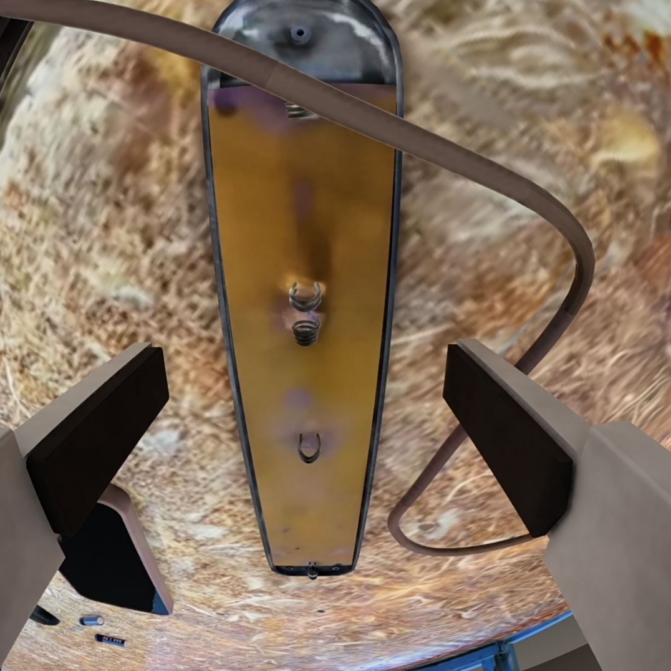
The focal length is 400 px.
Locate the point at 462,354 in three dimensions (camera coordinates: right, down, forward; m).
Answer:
(0.025, 0.004, 0.076)

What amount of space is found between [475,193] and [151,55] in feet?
0.281

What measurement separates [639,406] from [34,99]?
246 millimetres

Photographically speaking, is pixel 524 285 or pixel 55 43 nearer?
pixel 55 43

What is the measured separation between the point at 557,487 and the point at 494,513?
164mm

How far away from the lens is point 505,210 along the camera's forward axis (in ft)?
0.317

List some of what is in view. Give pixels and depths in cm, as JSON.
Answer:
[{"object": "brown power cord", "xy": [199, 47], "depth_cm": 3.9}, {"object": "brown circuit board", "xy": [283, 297], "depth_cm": 9.8}]

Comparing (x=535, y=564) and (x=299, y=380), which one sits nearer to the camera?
(x=299, y=380)

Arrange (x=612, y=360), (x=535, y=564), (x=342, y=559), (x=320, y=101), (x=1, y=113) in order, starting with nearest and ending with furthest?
1. (x=320, y=101)
2. (x=1, y=113)
3. (x=612, y=360)
4. (x=342, y=559)
5. (x=535, y=564)

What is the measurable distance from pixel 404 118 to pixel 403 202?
2.1 cm

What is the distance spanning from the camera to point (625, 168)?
3.52 inches

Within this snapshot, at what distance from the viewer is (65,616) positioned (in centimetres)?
30.0

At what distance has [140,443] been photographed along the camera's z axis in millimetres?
138

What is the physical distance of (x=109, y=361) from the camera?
68 mm

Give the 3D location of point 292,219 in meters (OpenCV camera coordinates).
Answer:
(-0.010, -0.026, 0.087)

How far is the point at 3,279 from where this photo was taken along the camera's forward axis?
97 millimetres

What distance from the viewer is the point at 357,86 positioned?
7.2 centimetres

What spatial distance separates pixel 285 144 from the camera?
0.078m
